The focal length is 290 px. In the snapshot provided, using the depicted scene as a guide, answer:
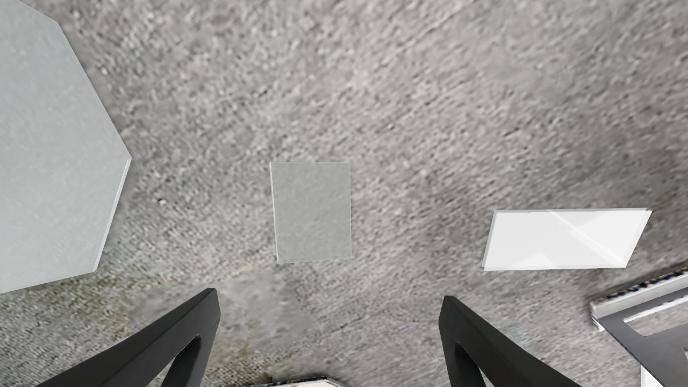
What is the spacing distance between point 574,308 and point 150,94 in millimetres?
244

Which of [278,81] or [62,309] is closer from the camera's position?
[278,81]

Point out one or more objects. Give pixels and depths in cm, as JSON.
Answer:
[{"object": "grey set square", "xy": [623, 306], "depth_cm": 16.7}]

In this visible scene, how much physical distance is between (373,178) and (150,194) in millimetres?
102

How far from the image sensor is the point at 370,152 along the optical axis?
0.130 metres

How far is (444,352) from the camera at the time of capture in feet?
0.334

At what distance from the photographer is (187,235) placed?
144mm

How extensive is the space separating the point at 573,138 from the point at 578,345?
0.140 meters

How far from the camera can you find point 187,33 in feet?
0.357

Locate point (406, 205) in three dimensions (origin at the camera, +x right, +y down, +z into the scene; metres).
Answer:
(0.030, 0.006, 0.141)

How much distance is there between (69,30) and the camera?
107 mm

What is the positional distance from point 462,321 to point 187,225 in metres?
0.125

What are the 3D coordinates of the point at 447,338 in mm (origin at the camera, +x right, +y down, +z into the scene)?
(35, 49, 100)

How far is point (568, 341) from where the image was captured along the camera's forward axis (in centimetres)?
18.4

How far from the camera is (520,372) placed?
63 millimetres

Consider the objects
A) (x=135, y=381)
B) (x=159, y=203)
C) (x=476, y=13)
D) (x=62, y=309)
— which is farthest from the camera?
(x=62, y=309)

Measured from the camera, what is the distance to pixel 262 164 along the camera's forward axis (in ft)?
0.428
